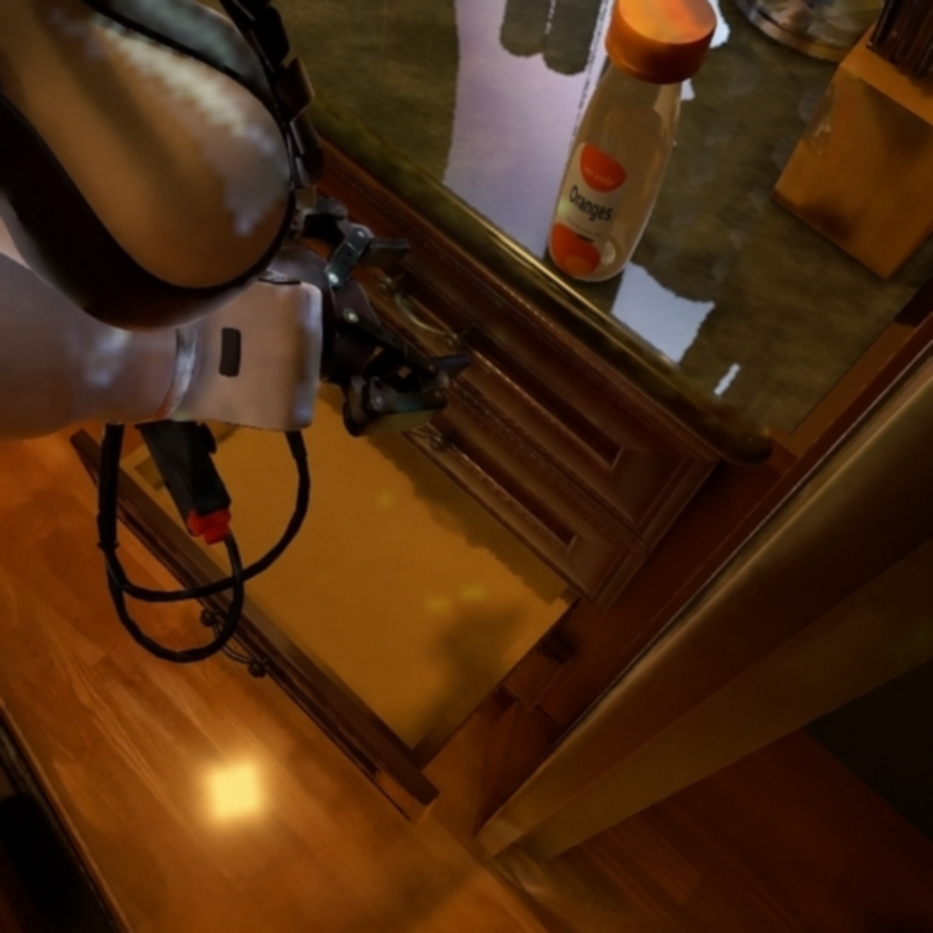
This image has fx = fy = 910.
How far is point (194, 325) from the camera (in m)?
0.389
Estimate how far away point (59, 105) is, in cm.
23.3
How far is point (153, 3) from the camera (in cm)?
24.5
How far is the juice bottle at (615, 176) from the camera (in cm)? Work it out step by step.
True span ≈ 5.8 cm
Opposite edges: (567, 161), (658, 189)
Span in pixels = √((658 − 567)² + (189 − 161)²) = 95 px
Depth = focal length × true span ÷ span in pixels = 910 × 5.8 ÷ 95 = 55.6 cm
